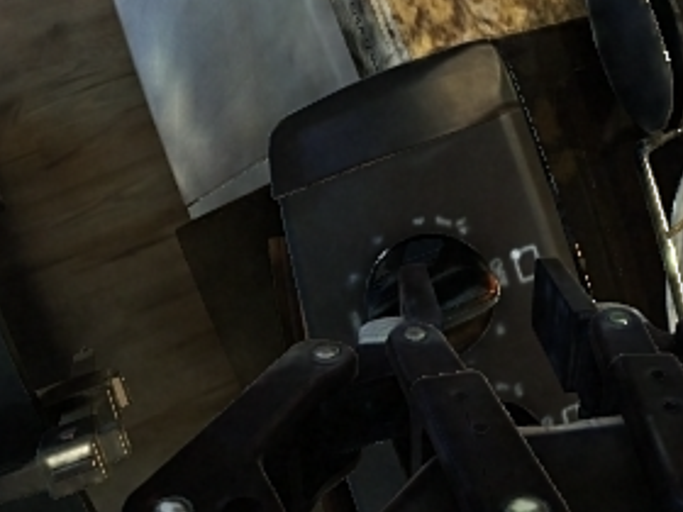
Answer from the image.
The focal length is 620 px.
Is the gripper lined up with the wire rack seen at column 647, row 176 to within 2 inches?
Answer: no
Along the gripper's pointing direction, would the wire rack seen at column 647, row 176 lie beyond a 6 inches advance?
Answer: no
